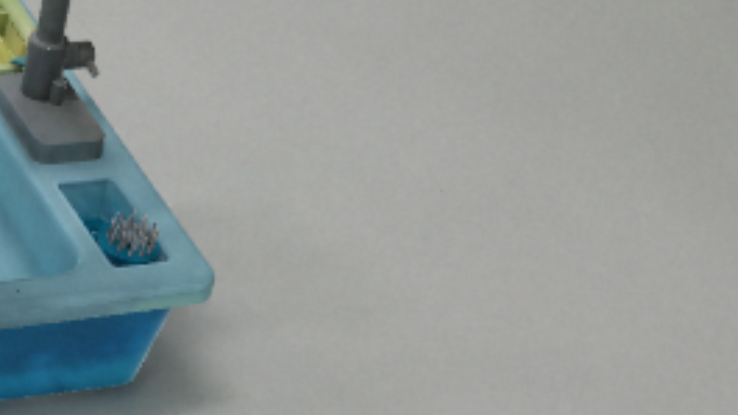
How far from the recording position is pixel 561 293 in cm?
218.0

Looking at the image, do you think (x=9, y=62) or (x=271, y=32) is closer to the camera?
(x=9, y=62)

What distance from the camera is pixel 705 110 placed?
2434mm

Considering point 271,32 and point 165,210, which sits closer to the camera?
point 165,210

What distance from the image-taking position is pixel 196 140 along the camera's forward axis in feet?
7.369

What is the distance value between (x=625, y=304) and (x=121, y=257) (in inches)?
16.47

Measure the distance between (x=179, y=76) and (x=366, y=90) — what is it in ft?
0.465

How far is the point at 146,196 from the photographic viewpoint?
1.993 meters

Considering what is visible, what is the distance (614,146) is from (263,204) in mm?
306

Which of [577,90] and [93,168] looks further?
[577,90]

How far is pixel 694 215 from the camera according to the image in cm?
230.2

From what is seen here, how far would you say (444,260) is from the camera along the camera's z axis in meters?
2.184

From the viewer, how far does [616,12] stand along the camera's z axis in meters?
2.535

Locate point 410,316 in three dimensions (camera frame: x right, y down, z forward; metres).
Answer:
(0.028, 0.073, 2.119)

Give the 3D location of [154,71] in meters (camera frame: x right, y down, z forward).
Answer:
(-0.157, -0.100, 2.313)

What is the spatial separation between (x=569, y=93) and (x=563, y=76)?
24 millimetres

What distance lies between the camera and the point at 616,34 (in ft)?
8.216

